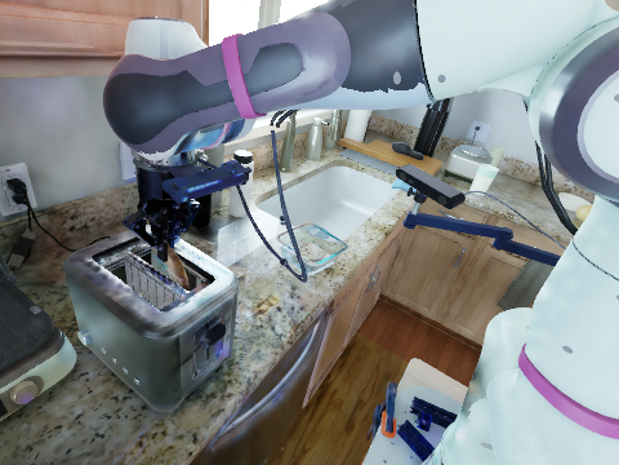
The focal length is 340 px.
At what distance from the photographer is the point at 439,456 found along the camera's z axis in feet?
1.63

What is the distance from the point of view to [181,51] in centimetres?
40.0

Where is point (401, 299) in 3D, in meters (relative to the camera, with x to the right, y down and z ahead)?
(0.565, 0.409, 2.121)

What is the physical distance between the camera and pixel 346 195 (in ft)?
6.18

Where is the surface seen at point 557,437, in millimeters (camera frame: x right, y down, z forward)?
(219, 181, 307)

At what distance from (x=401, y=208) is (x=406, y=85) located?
118.8cm

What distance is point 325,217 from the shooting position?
68.40 inches

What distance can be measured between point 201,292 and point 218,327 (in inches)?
2.65

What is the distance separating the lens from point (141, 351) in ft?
1.66

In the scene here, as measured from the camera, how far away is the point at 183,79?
29.8 cm

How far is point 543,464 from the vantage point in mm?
304

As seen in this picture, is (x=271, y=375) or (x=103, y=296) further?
(x=271, y=375)

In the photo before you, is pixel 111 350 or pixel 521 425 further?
pixel 111 350

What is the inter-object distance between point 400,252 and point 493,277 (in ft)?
1.60

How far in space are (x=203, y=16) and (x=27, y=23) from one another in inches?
11.33

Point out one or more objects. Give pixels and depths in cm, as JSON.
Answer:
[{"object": "chopping board", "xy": [370, 149], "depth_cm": 188.0}, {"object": "wooden cabinet door", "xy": [476, 299], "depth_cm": 188.5}, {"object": "silver toaster", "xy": [157, 355], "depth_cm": 49.6}]

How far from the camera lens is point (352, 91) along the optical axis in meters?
0.28

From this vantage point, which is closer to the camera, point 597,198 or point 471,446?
point 597,198
